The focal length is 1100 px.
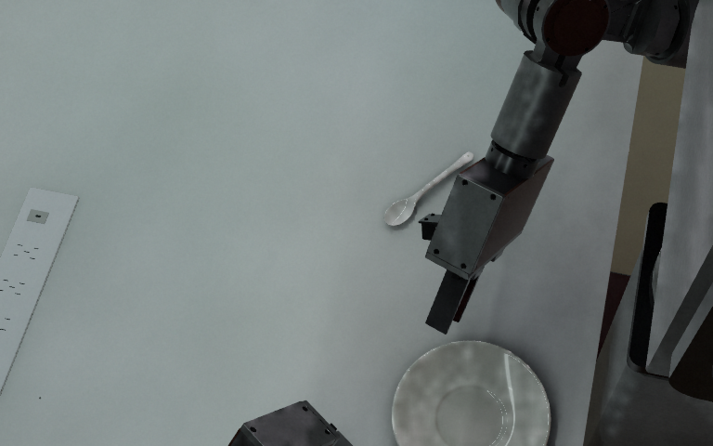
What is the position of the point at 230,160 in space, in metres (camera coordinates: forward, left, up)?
(1.207, 0.138, 0.069)

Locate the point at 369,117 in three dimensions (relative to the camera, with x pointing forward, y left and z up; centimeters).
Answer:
(122.2, -1.4, 11.7)

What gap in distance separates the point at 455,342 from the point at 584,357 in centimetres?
12.8

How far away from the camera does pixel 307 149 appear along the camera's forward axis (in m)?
1.208

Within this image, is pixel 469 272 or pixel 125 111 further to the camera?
pixel 125 111

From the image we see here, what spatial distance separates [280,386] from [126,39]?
0.469 metres

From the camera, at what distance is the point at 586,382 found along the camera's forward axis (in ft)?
3.510

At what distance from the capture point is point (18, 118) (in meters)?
1.248

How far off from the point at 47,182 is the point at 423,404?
0.482 meters

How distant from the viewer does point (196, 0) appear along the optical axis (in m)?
1.310

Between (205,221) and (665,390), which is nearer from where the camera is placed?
(665,390)

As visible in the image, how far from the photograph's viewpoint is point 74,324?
1129mm

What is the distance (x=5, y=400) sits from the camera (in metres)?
1.096

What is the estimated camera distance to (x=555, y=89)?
0.919 metres

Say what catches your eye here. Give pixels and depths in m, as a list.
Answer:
- white spoon (396, 211): 1.163 m

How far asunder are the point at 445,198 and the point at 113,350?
0.378m

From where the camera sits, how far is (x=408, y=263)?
3.735 feet

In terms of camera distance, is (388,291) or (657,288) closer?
(657,288)
